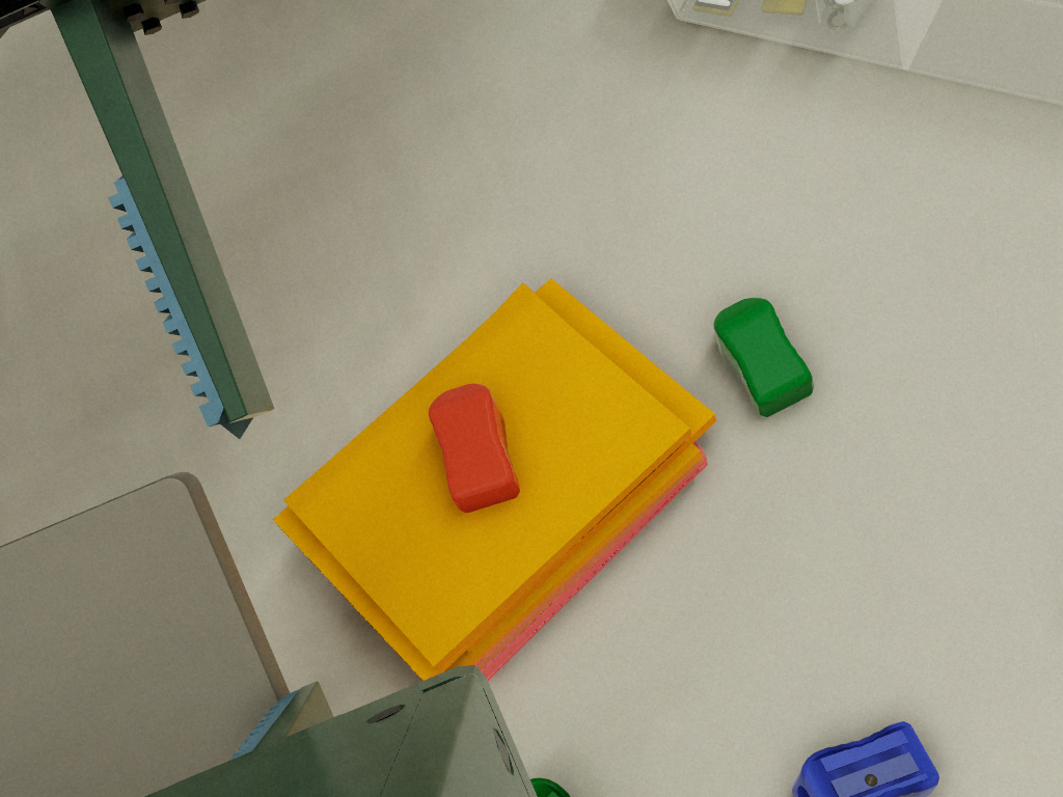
**Question:** Tell me if the red pencil sharpener near column 470, row 488 would slide into a 9.4 mm opening without touching the sides. (yes/no)
**Answer:** No

**Question:** If you measured the green pencil sharpener near column 740, row 326 with a tape, what would you get along its longest side in mm?
**Answer:** 37

**Question:** Determine whether the green pencil sharpener near column 740, row 326 is narrower than 40 mm. (yes/no)
**Answer:** Yes

